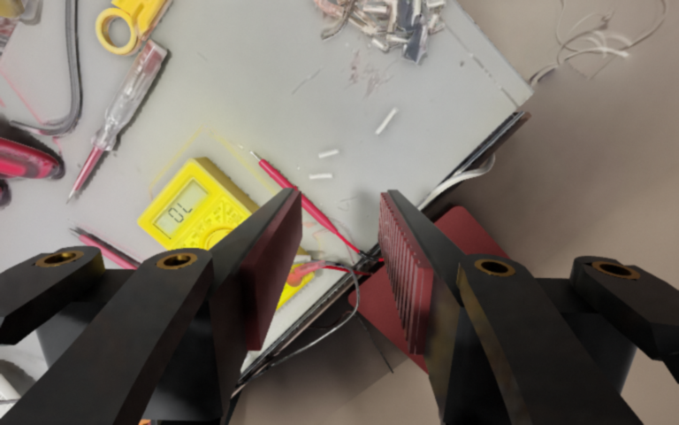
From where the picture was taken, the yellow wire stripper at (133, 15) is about 20.0 cm away.
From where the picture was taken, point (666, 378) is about 108.5 cm away.
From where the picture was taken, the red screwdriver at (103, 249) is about 24.8 cm away.
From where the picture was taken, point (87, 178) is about 24.1 cm away.
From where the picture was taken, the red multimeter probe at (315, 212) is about 23.6 cm away.
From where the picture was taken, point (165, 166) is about 23.7 cm away.
